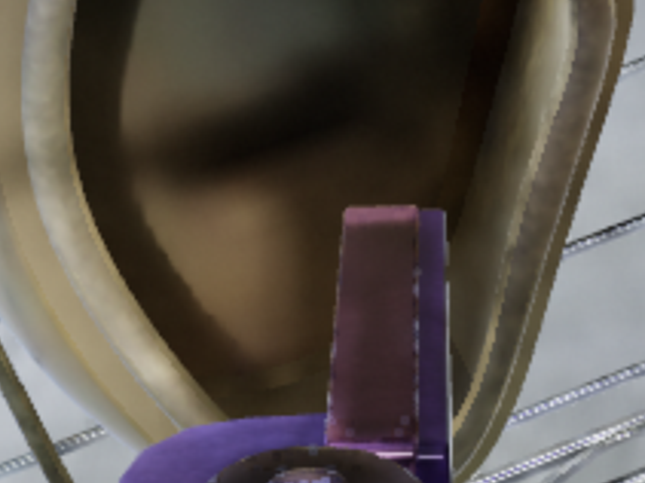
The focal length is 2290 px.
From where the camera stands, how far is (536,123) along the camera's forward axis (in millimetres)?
345

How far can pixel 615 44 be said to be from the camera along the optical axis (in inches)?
12.46

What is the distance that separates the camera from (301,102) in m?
0.37

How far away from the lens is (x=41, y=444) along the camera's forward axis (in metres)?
0.42

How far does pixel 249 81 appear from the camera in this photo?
1.199ft

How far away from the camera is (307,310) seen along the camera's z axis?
38.2 cm

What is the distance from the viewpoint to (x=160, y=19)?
36.0cm

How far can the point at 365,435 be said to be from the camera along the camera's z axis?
0.414ft
